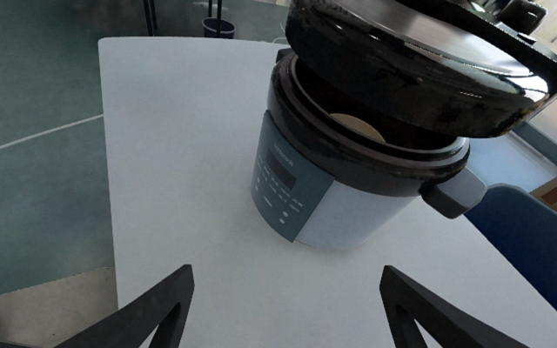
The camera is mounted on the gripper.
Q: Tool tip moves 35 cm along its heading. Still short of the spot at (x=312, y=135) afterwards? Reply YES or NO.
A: NO.
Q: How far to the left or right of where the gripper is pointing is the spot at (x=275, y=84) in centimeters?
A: Left by 0.9 cm.
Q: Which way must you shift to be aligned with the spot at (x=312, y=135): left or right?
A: Right.
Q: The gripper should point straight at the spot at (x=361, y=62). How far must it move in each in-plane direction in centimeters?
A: Right by 5.3 cm, up by 9.0 cm.
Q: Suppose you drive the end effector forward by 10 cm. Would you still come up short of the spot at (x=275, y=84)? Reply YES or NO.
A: YES.
